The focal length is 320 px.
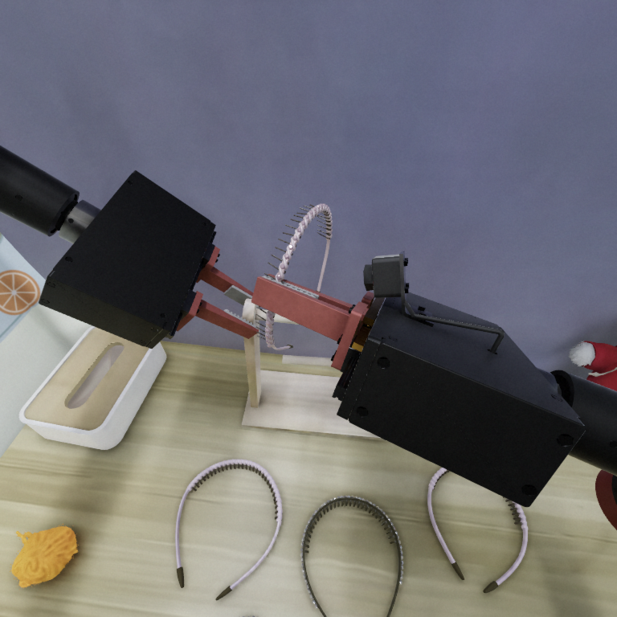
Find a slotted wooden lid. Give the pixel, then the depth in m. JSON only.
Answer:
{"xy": [95, 415], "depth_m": 0.443}

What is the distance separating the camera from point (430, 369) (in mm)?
131

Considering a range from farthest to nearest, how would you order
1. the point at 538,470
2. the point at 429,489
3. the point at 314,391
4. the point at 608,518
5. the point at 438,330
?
the point at 314,391
the point at 429,489
the point at 608,518
the point at 438,330
the point at 538,470

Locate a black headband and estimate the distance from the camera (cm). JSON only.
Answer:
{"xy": [381, 512], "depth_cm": 41.7}

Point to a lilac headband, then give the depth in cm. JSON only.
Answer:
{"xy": [270, 480], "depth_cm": 43.5}

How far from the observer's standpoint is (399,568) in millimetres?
381

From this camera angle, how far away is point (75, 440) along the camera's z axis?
453 millimetres

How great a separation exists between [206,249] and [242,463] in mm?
309

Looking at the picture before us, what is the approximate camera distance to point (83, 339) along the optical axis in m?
0.532

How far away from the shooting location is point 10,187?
224 mm

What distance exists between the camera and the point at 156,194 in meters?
0.302

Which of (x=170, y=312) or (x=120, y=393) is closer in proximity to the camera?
(x=170, y=312)

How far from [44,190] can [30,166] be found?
21mm

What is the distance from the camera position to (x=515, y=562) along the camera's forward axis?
0.392 meters

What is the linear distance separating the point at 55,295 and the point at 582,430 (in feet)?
1.016

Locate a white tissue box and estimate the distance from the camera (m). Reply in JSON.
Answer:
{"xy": [113, 428], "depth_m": 0.452}

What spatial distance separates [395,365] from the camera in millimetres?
135

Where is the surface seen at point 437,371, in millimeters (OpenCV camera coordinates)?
(53, 26, 130)

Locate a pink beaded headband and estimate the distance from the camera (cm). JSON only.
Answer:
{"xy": [318, 210], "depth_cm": 24.3}

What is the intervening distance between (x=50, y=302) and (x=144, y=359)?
296 millimetres

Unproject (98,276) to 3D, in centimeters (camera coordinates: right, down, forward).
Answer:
(-15.5, -2.3, 23.3)

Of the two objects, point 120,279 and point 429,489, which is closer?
point 120,279
